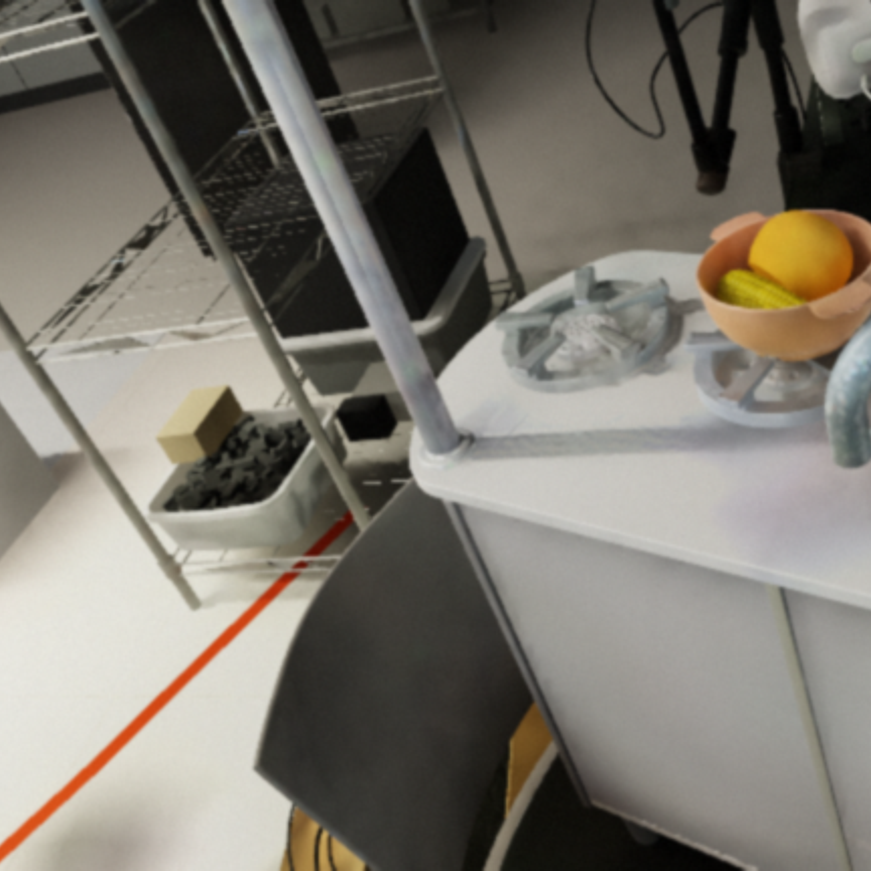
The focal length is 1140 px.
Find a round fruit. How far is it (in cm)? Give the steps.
Position in the image: (817, 255)
Endpoints: (762, 229), (848, 278)
Apparent size = sqrt((848 - 762)**2 + (278 - 229)**2) = 99 px
True size ~ 6.4 cm
Depth = focal length * true size / apparent size = 1140 * 6.4 / 99 = 73.7 cm
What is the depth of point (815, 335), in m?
0.705
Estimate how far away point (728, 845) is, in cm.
90.6
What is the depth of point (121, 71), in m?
1.489
